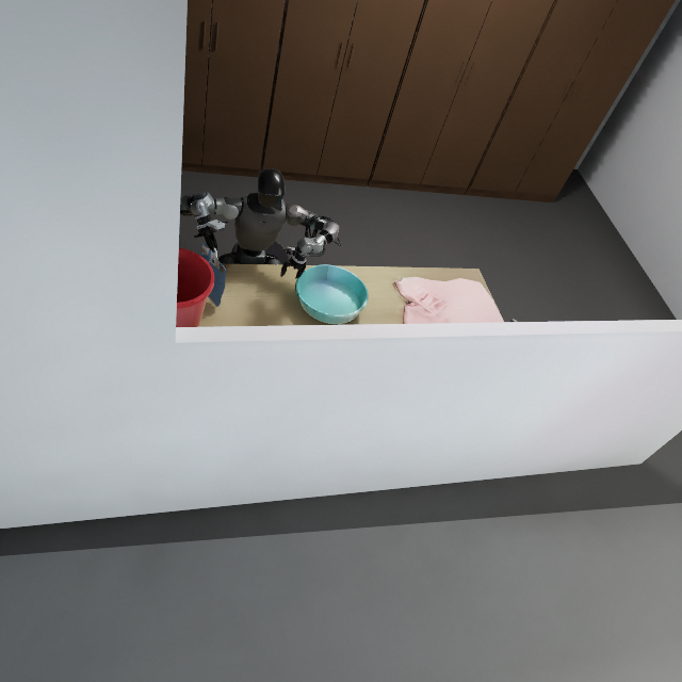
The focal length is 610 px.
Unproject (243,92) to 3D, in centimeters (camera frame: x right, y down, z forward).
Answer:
(-64.1, -163.5, 401.8)

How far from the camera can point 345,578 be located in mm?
2813

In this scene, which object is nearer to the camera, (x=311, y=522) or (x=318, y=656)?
(x=318, y=656)

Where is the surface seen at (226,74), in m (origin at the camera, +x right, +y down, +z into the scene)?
(-0.732, -1.705, 3.904)

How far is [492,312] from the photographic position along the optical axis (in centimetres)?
307.5

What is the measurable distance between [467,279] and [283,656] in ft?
6.49

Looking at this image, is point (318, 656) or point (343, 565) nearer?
point (318, 656)

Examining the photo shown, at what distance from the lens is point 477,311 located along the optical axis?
305.5 centimetres

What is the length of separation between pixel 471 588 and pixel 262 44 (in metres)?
3.34

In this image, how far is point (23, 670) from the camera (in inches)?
91.06

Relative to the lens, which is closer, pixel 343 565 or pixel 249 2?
pixel 343 565

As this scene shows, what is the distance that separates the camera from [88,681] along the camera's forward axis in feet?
7.67

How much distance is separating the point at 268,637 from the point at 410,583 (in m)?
0.71

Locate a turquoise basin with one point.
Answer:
(317, 290)

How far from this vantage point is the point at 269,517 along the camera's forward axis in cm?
291.5

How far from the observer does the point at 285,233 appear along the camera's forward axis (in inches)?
167.03

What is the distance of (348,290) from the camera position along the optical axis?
2.94 m

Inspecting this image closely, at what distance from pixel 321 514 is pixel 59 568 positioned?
1.17 meters
